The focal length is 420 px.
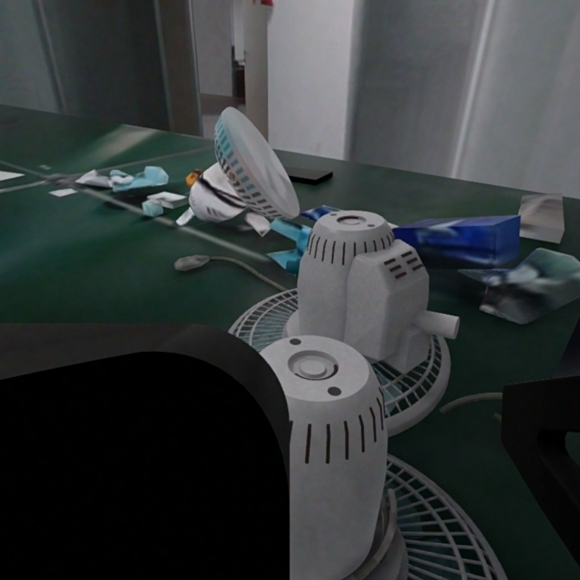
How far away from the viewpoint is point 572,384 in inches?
2.99

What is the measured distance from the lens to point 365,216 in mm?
355

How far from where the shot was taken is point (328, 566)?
203 millimetres

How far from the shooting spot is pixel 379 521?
0.248 meters

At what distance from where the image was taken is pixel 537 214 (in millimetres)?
782

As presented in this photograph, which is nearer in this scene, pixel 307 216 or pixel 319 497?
pixel 319 497

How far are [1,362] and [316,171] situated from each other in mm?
1096

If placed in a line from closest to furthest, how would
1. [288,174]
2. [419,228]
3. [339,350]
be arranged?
[339,350] → [419,228] → [288,174]

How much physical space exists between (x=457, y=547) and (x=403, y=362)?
134 millimetres

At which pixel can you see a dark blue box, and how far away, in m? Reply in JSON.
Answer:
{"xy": [434, 242], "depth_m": 0.595}

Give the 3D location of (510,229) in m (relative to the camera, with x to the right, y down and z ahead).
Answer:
(0.310, -0.085, 0.587)

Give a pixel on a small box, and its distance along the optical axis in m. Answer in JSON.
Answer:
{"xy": [536, 214], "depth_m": 0.782}

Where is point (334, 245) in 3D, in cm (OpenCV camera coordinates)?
(3.5, -3.5, 32.6)

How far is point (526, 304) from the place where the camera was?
0.522 m

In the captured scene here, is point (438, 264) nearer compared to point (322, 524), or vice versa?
point (322, 524)

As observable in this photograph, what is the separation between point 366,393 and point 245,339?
10.40 inches

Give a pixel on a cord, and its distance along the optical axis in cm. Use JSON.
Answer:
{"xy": [444, 409], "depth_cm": 34.2}

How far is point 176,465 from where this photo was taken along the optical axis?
25 mm

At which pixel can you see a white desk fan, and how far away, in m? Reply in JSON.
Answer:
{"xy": [360, 260], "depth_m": 0.317}

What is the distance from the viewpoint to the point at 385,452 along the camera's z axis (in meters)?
0.204

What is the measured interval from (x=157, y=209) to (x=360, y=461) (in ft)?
2.370
